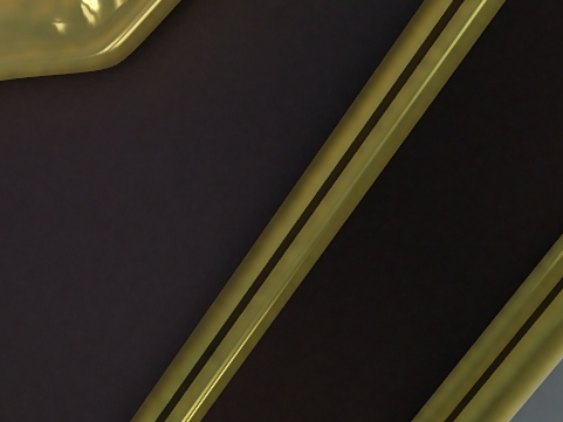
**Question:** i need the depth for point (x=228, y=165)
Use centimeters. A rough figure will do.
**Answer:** 12

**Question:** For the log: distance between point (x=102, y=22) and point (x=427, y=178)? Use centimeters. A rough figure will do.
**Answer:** 4

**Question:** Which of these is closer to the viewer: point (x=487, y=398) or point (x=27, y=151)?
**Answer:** point (x=487, y=398)

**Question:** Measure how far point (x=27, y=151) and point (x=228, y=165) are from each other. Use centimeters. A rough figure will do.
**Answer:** 3

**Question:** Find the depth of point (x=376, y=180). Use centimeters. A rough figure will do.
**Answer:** 11

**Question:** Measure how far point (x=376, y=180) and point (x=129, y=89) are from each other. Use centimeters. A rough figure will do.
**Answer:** 4

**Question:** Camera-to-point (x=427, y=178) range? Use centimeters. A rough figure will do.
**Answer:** 11

